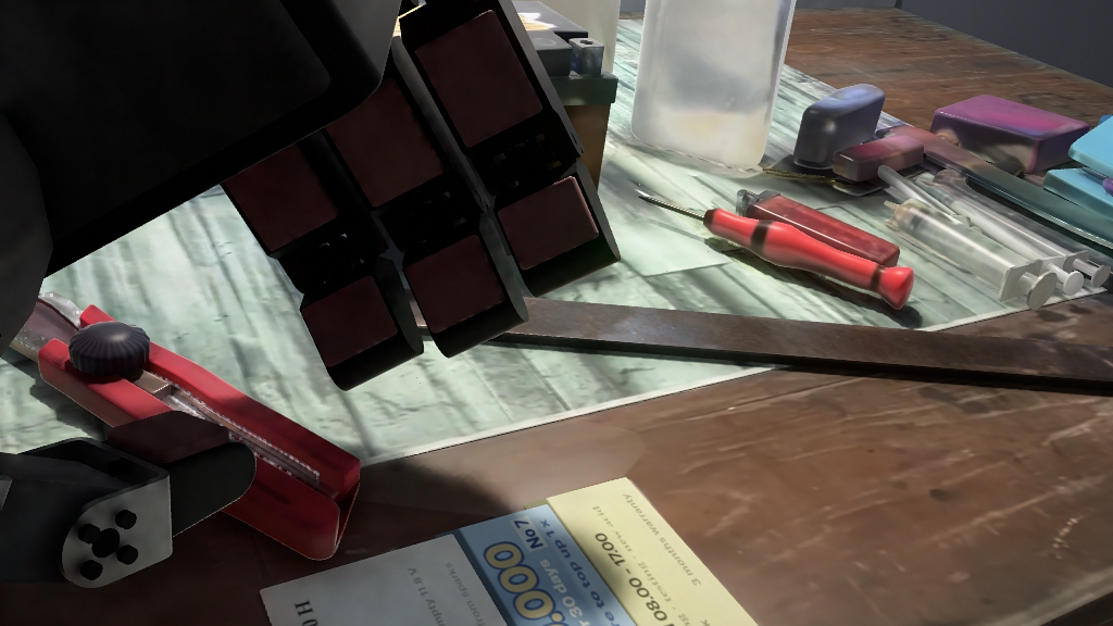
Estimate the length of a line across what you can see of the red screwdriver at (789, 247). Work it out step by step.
Physical size ≈ 13.1 cm
Edges: (641, 195), (911, 291)
Apparent size = √((911 − 641)² + (291 − 195)²) = 287 px
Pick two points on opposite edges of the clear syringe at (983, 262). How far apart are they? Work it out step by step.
Physical size ≈ 8.1 cm
Edges: (893, 218), (1050, 295)
Apparent size = √((1050 − 893)² + (295 − 218)²) = 175 px
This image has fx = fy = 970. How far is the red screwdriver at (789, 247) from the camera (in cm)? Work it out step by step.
Distance = focal length × physical size / apparent size = 970 × 13.1 / 287 = 44.3 cm
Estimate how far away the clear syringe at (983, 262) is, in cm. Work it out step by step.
Distance = focal length × physical size / apparent size = 970 × 8.1 / 175 = 44.9 cm
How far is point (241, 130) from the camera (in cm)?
9.4
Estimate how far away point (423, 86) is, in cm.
28.0
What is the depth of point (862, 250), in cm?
42.7
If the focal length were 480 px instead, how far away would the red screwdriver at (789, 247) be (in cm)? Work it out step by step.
Distance = focal length × physical size / apparent size = 480 × 13.1 / 287 = 21.9 cm
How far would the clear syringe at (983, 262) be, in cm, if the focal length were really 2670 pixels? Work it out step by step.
Distance = focal length × physical size / apparent size = 2670 × 8.1 / 175 = 123.6 cm
